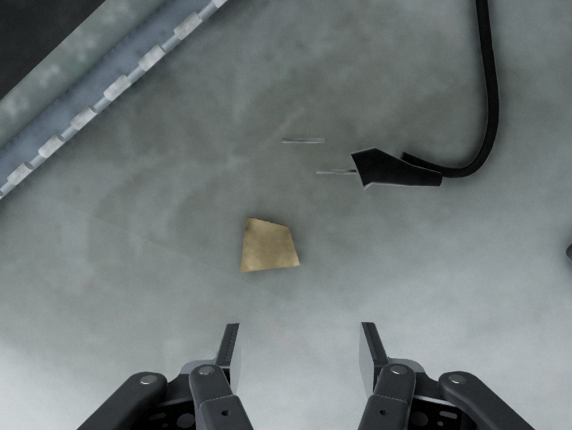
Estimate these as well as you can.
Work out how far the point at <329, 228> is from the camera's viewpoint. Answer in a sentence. As far as I can tell, the point at <329, 228> is 0.264 m from the camera.
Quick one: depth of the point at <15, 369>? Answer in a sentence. The camera is separated from the point at <15, 369> by 0.285 m.
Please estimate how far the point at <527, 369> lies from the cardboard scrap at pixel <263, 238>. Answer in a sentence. The straight-line distance between the point at <527, 369> and the cardboard scrap at pixel <263, 238> is 0.194 m.
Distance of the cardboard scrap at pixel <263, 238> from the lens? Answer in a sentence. The cardboard scrap at pixel <263, 238> is at a depth of 0.263 m.
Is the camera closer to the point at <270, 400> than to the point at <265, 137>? No
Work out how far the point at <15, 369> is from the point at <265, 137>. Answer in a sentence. The segment joining the point at <15, 369> and the point at <265, 137> has a length of 0.219 m.
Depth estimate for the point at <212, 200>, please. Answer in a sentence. Along the camera's viewing axis, the point at <212, 200> is 0.261 m out.
